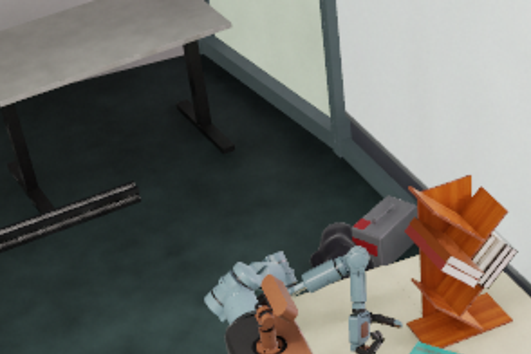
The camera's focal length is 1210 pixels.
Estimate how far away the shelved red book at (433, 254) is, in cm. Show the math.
Real span ≈ 27.4 cm
Opposite edges: (404, 231), (474, 287)
Apparent span = sqrt((474 - 404)^2 + (287 - 231)^2) = 90 px
Depth = focal length * real span / apparent span = 1210 * 27.4 / 90 = 368.4 cm
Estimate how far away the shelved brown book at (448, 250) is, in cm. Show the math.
Real span ≈ 27.2 cm
Opposite edges: (414, 216), (477, 279)
Apparent span = sqrt((477 - 414)^2 + (279 - 216)^2) = 89 px
Depth = focal length * real span / apparent span = 1210 * 27.2 / 89 = 369.8 cm
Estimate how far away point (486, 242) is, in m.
3.68
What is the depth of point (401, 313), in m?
4.02
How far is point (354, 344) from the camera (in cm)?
365.5
